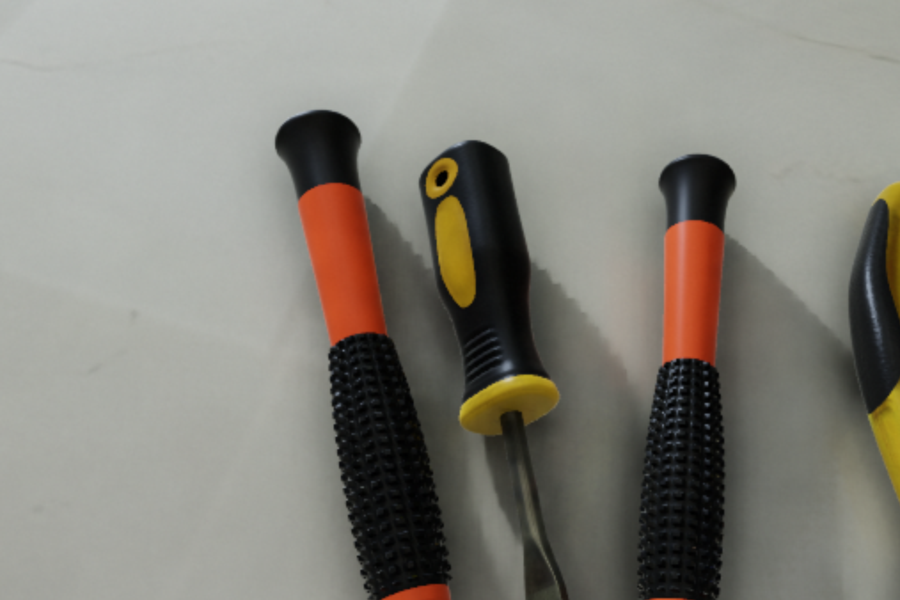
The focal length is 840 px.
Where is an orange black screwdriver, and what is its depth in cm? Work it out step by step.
Pixel: (694, 457)
Edge pixels: (640, 496), (723, 500)
Apparent span = √((723 - 640)² + (500 - 496)²) = 83 px
True span ≈ 1.4 cm
Distance from the camera = focal length · true span / apparent span = 840 · 1.4 / 83 = 14.2 cm
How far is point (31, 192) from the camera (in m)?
0.156
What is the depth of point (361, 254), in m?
0.149
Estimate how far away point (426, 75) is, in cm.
19.3
